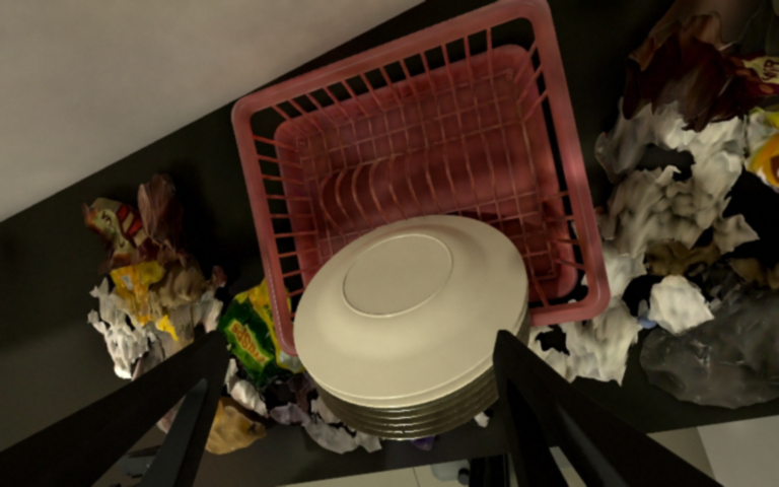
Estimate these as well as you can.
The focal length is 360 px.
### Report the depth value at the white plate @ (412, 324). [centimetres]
The distance from the camera to the white plate @ (412, 324) comes out to 30.9 cm.

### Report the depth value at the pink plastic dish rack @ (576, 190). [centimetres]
The distance from the camera to the pink plastic dish rack @ (576, 190) comes out to 32.9 cm.

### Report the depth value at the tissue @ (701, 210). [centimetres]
The distance from the camera to the tissue @ (701, 210) comes out to 38.3 cm.

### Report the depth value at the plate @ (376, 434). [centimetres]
The distance from the camera to the plate @ (376, 434) comes out to 30.7 cm.

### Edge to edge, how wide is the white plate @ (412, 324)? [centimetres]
Width-wise, the white plate @ (412, 324) comes in at 23.7 cm.

